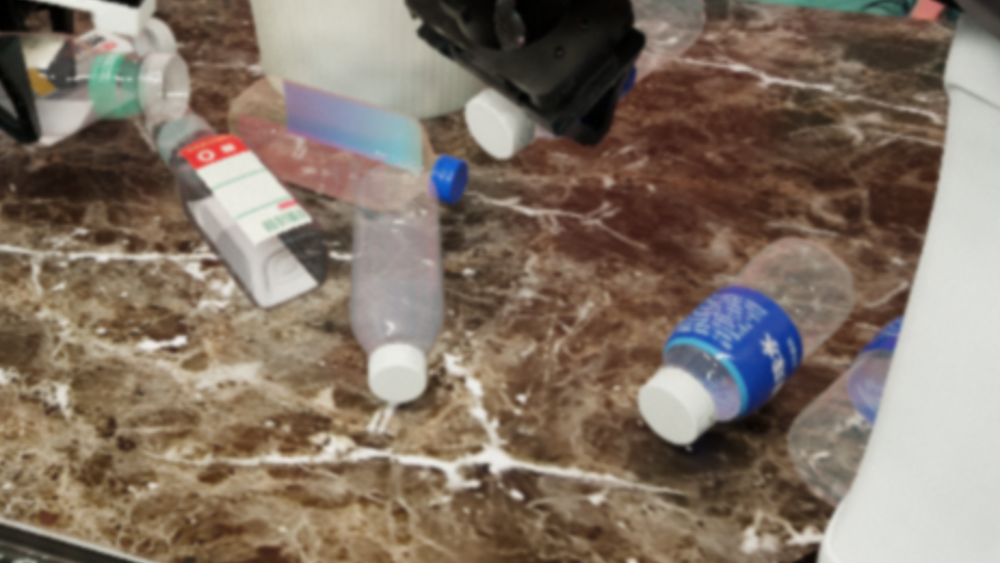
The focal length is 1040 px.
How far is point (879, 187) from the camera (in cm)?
74.8
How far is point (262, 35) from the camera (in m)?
0.840
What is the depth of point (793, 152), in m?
0.785
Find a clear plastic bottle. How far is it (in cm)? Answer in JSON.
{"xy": [96, 92], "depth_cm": 61.7}
